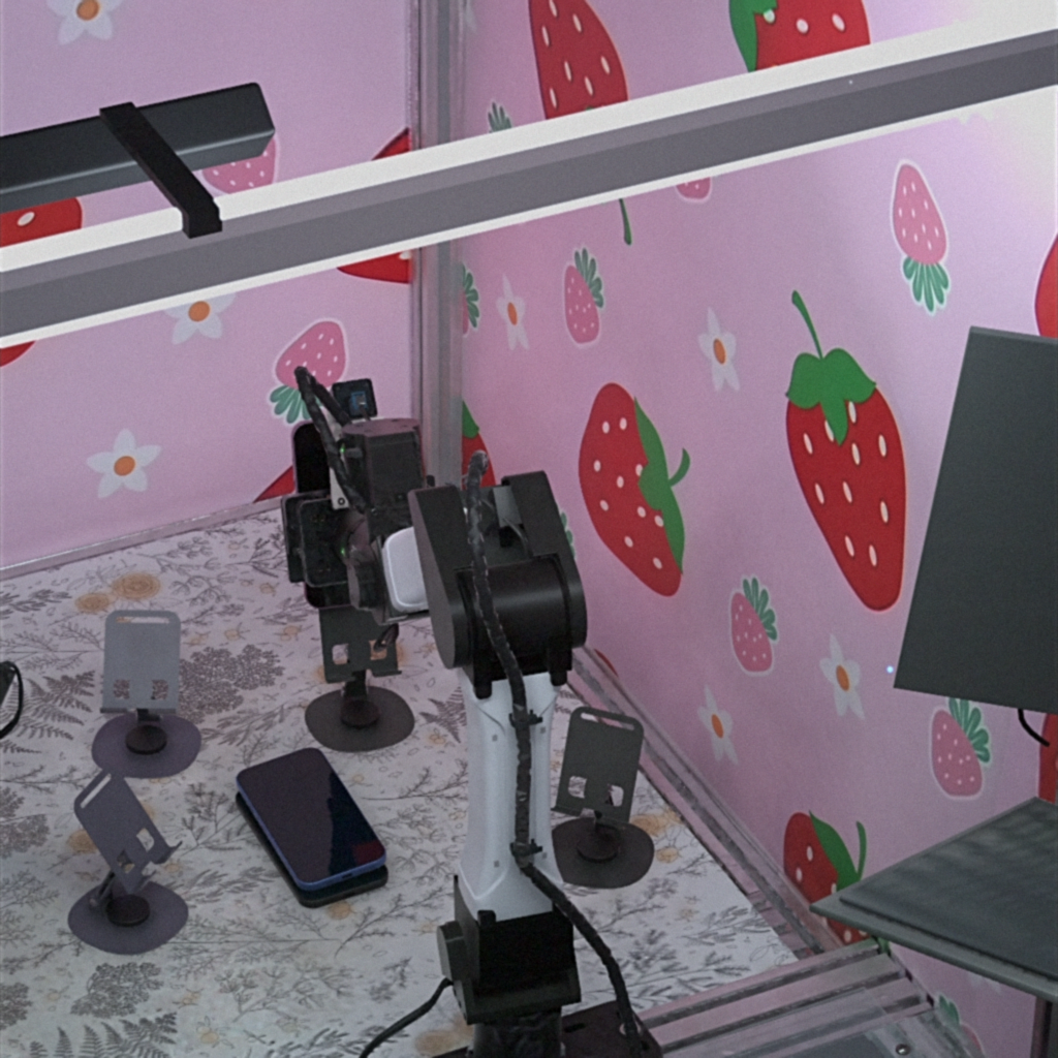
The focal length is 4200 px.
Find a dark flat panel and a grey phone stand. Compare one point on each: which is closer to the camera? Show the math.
Dark flat panel: at (1017, 862), depth ≈ 253.0 cm
Grey phone stand: at (133, 906), depth ≈ 309.1 cm
Comparison: 253.0 < 309.1
Closer to the camera: dark flat panel
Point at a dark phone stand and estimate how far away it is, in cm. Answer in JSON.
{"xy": [371, 729], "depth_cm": 328.2}
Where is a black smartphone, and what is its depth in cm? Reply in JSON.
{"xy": [339, 891], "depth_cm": 310.6}
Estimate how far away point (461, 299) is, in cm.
352.6
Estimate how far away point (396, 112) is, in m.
3.441
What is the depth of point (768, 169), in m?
2.910
